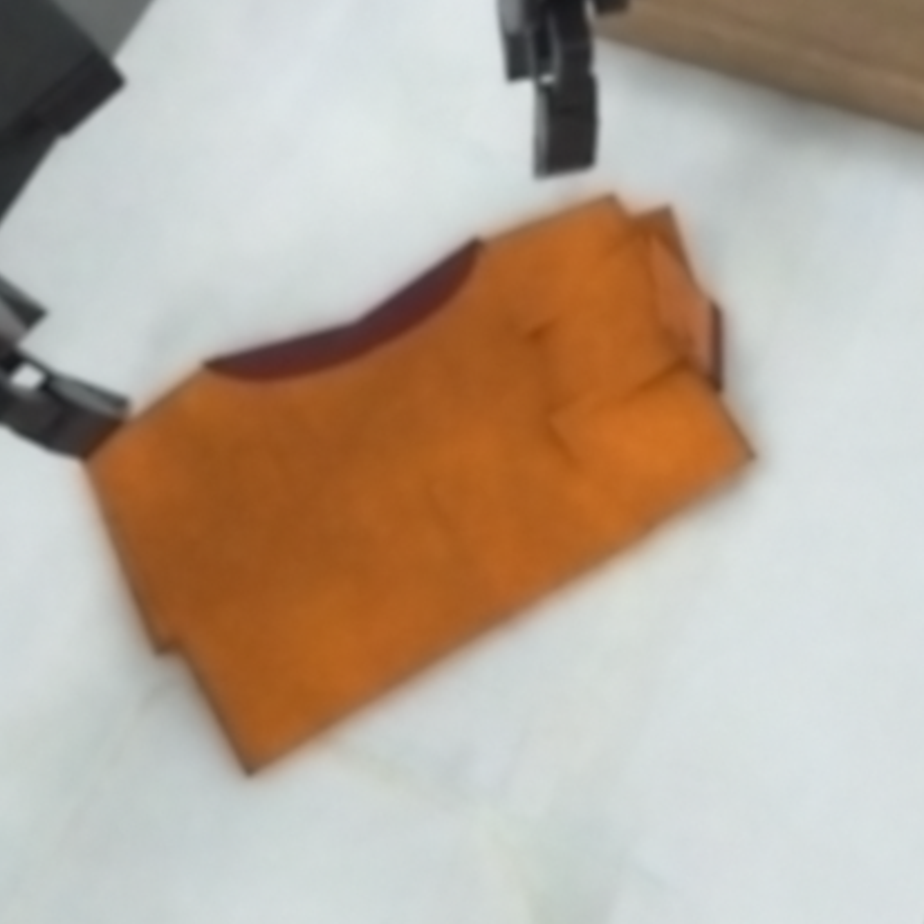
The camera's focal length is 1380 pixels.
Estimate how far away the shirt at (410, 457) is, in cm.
69.6
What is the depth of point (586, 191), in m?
0.812
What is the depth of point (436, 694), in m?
0.694
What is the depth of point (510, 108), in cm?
82.9
